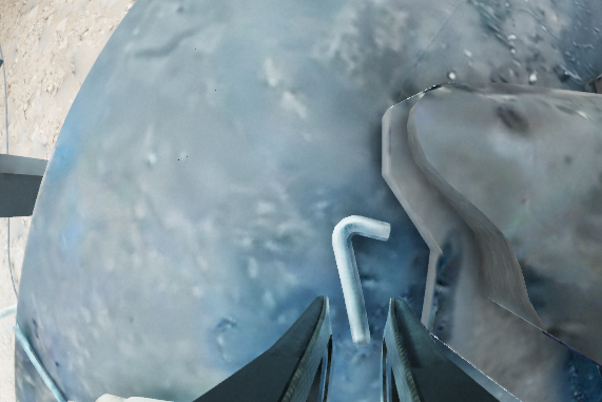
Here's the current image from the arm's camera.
Query: Which way is point (278, 0) from the hand, and how far along each of the hand's axes?
Result: Left 33 mm; up 98 mm; forward 57 mm.
Query: Along the tool's pointing axis, how far past the tip is point (24, 170)?
Result: Roughly 85 mm.
Query: Determine the left-right offset of point (24, 170) from the fingertips.
Result: Left 289 mm.
Query: how to center the jaws on the silver hex key? left or right, up or down, how much
Result: Left 3 mm; up 22 mm.
Query: wrist cam says up or down from the tool axis for point (24, 170)?
Result: Up.
